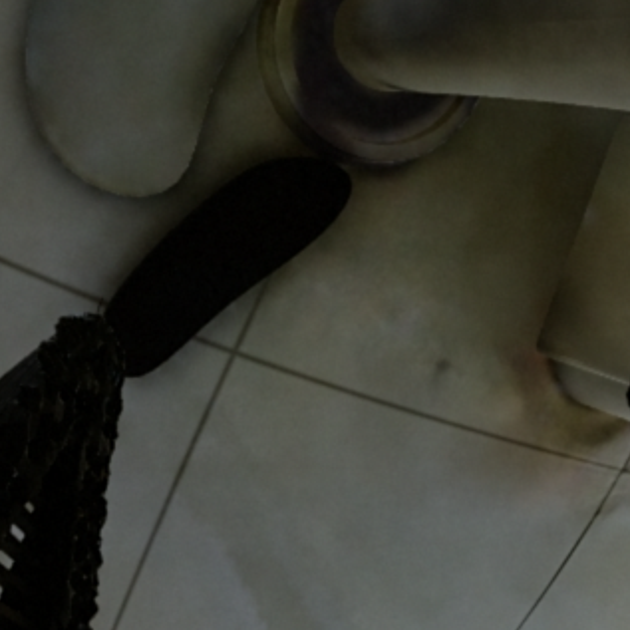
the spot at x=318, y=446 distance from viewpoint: 28 centimetres
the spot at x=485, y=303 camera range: 29 centimetres
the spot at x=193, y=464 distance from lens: 27 centimetres
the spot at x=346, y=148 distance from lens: 23 centimetres
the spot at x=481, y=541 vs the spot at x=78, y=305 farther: the spot at x=481, y=541
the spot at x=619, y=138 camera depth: 28 centimetres
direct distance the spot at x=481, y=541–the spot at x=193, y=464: 20 centimetres
